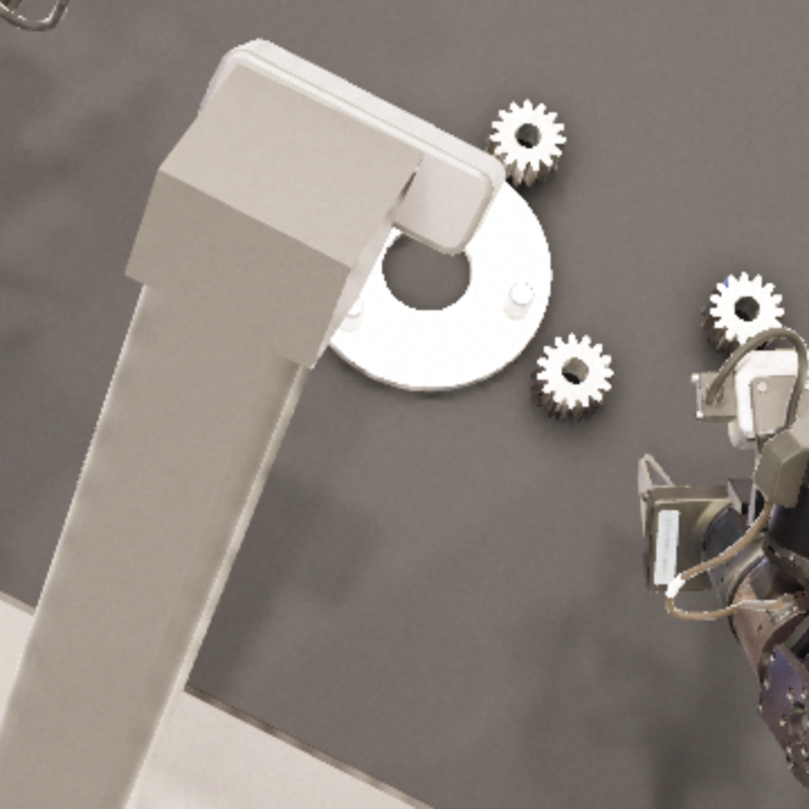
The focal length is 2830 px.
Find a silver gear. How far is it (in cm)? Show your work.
Position in the image: (580, 396)
Opposite edges: (537, 362), (606, 396)
Span in the image = sqrt((606 - 537)^2 + (396 - 362)^2) = 77 px
Real span ≈ 4.3 cm
Distance = focal length * real span / span in the image = 2830 * 4.3 / 77 = 158.0 cm
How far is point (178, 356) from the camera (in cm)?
109.1
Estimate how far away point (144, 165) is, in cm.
155.4
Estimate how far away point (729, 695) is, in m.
1.507
